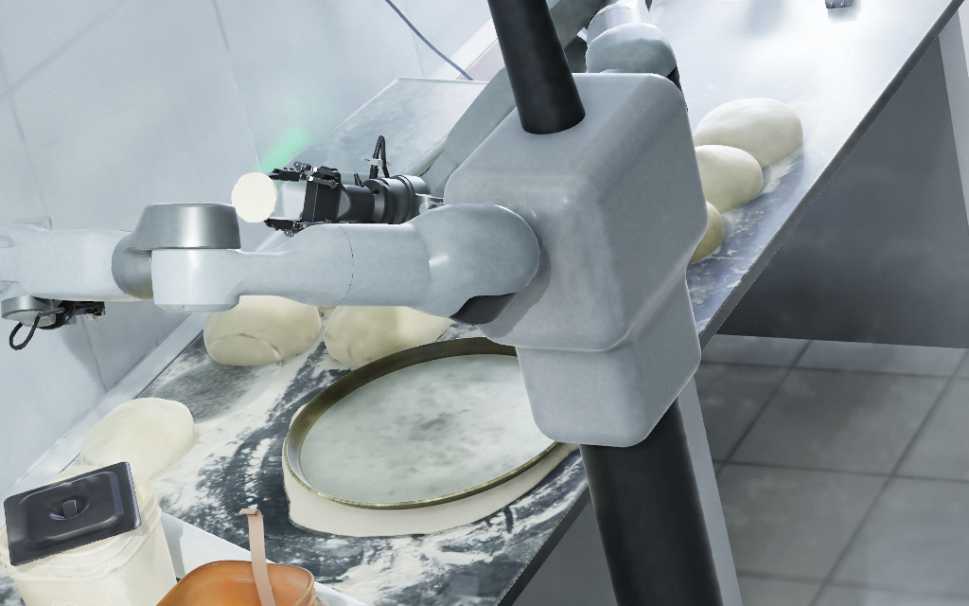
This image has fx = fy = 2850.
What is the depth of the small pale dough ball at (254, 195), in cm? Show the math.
Physical size ≈ 6.4 cm
Opposite edges: (254, 172), (254, 222)
Apparent size = 222 - 172 = 50 px
Distance = focal length × physical size / apparent size = 2850 × 6.4 / 50 = 364.8 cm
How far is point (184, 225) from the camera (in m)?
2.883
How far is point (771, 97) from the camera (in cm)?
451.7
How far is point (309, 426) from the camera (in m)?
3.903
